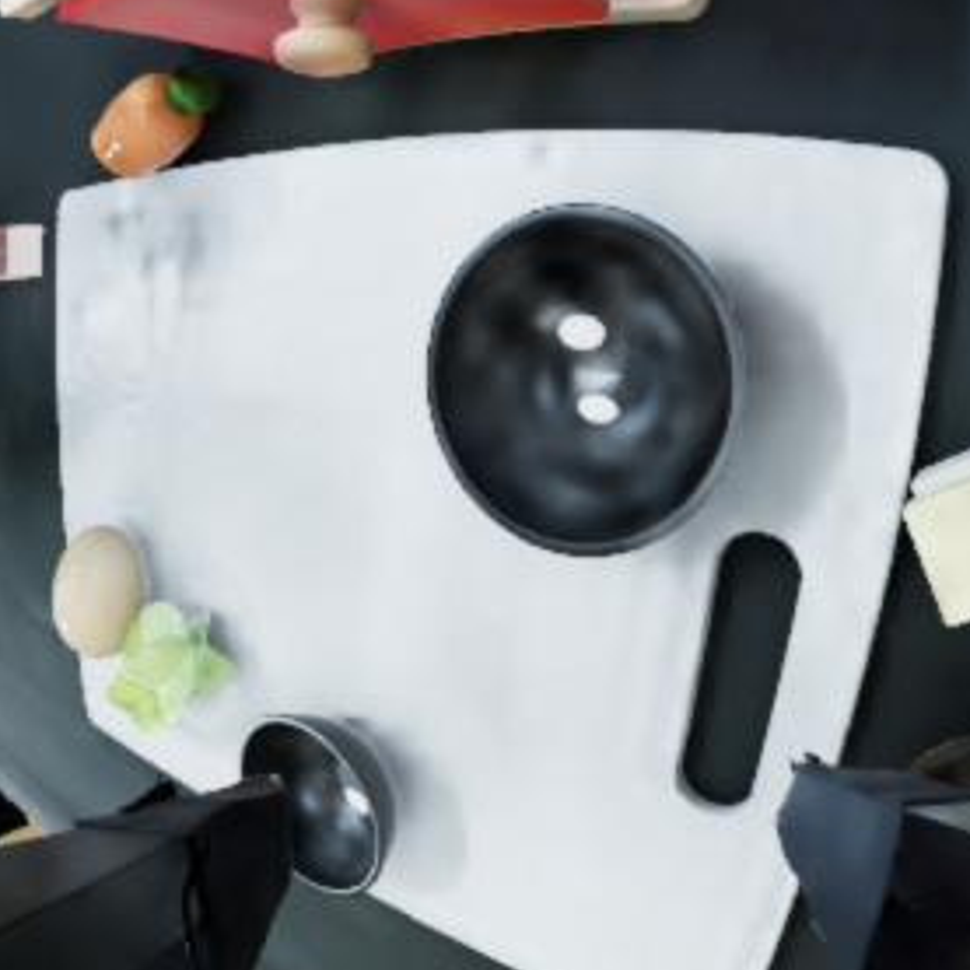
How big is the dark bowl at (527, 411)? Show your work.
True size ~ 8.0 cm
Edge pixels: (588, 203), (588, 555)
Size in the image = 555 - 203 = 352 px
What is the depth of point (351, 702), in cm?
29.3
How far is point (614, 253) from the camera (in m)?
0.185
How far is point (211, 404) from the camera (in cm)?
29.3
